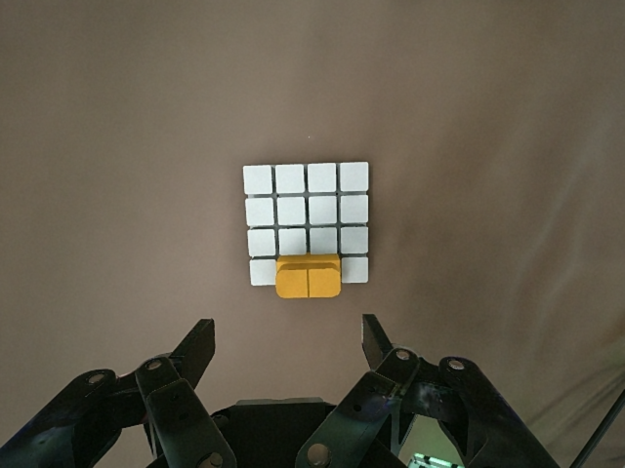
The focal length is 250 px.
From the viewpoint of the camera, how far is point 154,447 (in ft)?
0.266

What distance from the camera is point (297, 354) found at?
31.0 cm

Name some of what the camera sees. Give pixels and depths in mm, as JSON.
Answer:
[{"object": "yellow block", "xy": [323, 282], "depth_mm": 230}]

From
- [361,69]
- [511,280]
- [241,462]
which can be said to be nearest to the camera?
[241,462]

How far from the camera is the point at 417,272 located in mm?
292

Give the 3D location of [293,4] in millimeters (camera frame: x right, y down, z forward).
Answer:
(-19, -226, 250)

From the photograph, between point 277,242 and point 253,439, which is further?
point 277,242

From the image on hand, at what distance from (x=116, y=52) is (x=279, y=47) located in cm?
16.6

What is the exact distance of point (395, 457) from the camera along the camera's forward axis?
6.8 cm

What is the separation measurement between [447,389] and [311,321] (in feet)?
0.716

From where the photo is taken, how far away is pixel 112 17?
25.3cm

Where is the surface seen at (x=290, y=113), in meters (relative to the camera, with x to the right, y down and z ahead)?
(-0.023, -0.126, 0.266)

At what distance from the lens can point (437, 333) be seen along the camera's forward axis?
0.997ft

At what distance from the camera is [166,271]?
29.4 centimetres

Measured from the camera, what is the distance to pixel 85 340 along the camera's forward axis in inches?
12.16

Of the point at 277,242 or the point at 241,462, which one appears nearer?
the point at 241,462

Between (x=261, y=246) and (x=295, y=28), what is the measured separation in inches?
8.69

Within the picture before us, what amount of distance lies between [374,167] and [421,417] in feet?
1.042
